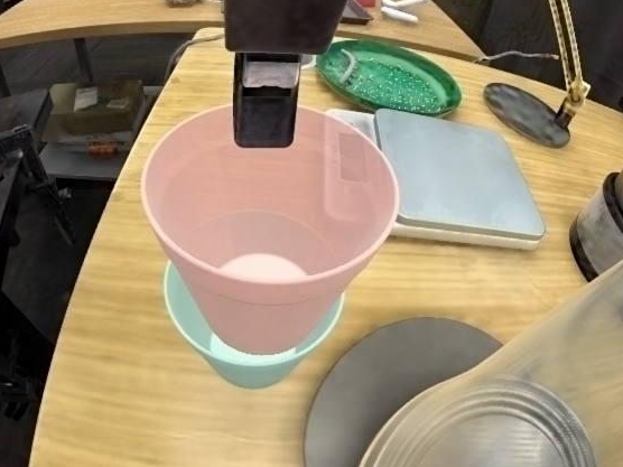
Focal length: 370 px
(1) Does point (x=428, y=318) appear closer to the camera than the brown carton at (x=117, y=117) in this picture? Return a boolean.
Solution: True
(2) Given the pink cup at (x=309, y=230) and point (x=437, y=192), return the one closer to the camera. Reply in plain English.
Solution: Looking at the pink cup at (x=309, y=230) and point (x=437, y=192), what sits nearer the lens is the pink cup at (x=309, y=230).
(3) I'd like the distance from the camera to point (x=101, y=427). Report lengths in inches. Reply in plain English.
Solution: The camera sees point (x=101, y=427) at a depth of 6.7 inches.
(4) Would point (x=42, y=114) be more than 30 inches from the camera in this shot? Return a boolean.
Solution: False
